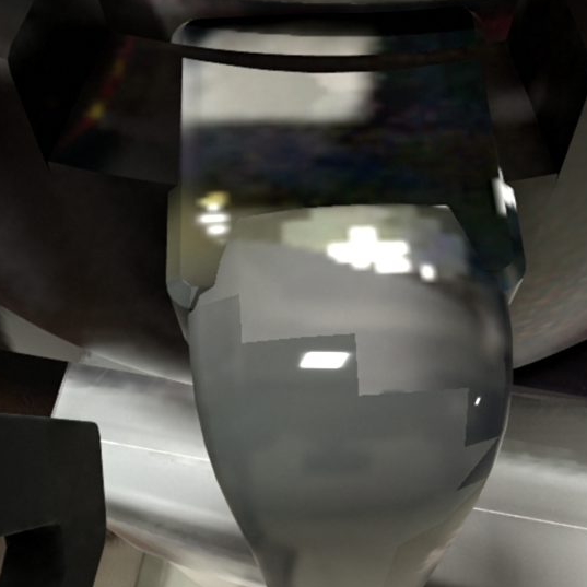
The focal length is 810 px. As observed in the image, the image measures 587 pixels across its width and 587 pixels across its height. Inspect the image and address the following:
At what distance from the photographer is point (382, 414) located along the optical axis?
0.090m

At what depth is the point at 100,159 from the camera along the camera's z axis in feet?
0.347

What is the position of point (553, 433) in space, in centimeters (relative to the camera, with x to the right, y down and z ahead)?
(7.5, 4.0, 22.9)

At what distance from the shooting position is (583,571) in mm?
280

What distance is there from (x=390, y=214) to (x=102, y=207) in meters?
0.039

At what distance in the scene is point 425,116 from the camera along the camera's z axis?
10.7 cm

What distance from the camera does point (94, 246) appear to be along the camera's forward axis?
121mm

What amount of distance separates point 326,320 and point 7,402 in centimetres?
45.1

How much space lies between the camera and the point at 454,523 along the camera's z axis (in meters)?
0.102

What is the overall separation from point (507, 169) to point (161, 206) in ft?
0.147

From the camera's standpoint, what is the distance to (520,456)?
0.981 ft

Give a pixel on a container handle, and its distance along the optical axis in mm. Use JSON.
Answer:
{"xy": [352, 344], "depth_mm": 90}

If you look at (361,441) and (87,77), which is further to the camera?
(87,77)

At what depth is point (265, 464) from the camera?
3.60 inches

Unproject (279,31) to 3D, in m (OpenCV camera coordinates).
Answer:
(-0.002, -0.036, 0.114)

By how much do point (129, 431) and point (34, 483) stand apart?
0.795ft

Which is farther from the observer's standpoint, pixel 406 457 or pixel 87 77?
pixel 87 77
